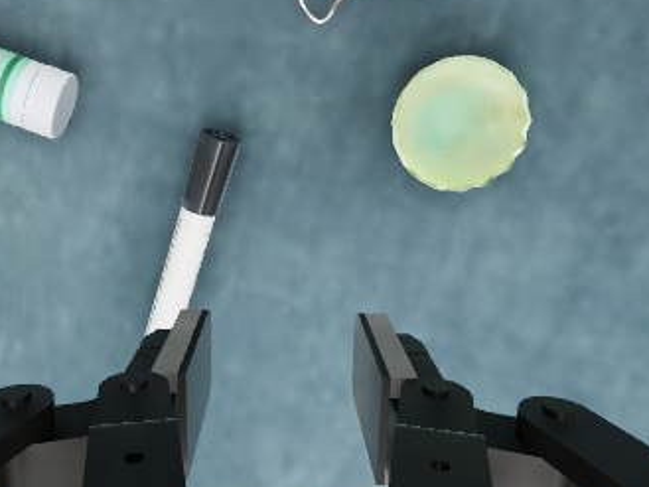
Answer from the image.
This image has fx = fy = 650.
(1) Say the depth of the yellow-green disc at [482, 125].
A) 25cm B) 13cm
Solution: A)
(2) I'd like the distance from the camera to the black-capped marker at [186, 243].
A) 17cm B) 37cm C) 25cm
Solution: C)
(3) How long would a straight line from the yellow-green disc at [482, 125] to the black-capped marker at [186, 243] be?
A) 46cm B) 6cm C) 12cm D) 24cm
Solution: C)
